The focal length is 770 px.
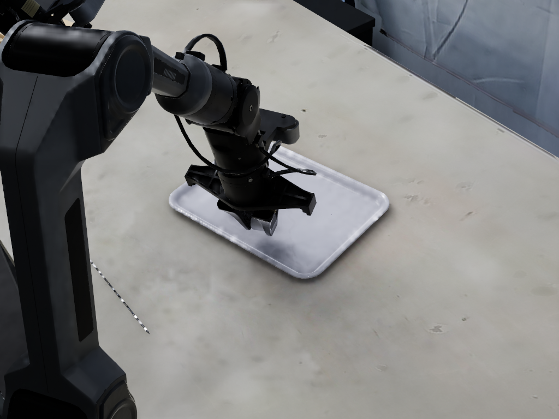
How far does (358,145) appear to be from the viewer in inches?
45.23

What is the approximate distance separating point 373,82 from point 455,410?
62.7 centimetres

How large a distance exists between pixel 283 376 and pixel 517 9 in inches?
28.82

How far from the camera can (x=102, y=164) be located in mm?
1152

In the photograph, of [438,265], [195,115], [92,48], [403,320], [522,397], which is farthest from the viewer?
[438,265]

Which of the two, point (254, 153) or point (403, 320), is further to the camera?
point (403, 320)

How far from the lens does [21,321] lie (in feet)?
6.283

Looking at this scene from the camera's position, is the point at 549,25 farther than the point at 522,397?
Yes

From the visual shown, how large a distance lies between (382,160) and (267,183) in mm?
276

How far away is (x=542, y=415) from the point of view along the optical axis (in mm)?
793

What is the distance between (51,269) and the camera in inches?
21.94

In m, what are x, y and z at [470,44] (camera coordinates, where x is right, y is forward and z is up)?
(0.335, 1.362, 0.290)

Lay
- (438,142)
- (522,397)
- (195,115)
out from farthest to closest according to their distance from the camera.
(438,142) > (522,397) > (195,115)

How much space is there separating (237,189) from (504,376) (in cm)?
35.6

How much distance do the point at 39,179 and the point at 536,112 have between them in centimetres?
98.4

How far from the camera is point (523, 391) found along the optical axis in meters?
0.815

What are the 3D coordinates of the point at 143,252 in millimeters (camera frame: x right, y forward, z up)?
(-176, 1007, -56)

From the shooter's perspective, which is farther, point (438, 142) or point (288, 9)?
point (288, 9)

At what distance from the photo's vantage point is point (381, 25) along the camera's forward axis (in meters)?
1.580

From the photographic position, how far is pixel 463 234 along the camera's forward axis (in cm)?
99.6

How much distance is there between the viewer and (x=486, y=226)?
1004 millimetres

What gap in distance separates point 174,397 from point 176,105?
1.069 ft

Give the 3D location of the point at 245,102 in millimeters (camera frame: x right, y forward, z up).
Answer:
(-34, 779, 108)
